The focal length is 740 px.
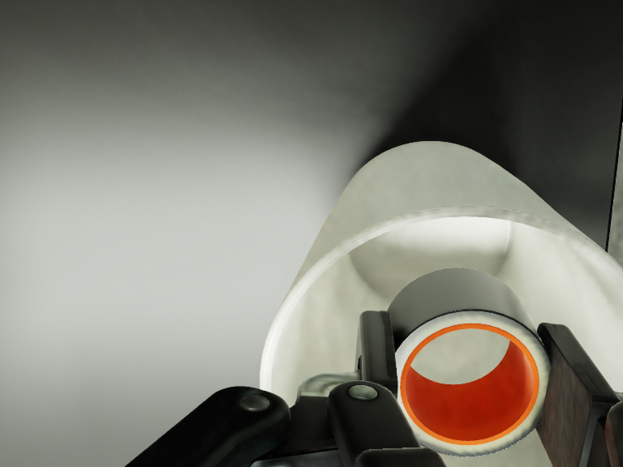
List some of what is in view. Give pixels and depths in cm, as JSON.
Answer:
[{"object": "tape roll", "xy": [462, 422], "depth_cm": 17.1}]

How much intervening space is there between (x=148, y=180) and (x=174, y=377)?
0.268 ft

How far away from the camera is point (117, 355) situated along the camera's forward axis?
0.967ft

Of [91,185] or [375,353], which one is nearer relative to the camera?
[375,353]

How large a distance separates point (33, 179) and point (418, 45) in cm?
14.6

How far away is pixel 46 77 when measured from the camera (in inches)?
10.16

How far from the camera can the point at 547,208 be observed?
0.171 m

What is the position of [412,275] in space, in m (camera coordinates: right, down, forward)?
(0.036, 0.015, 0.266)

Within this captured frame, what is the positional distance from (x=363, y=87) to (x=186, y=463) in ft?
0.561

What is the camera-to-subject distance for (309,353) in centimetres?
20.6

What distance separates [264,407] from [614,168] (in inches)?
7.15

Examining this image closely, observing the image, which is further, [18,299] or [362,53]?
[18,299]

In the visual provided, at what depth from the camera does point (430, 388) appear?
0.183m

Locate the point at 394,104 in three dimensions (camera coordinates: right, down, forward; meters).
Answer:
(0.028, -0.044, 0.253)

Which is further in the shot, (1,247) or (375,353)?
(1,247)

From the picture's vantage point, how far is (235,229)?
27.3 cm

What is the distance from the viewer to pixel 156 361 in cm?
29.4

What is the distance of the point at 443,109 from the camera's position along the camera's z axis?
0.252 metres
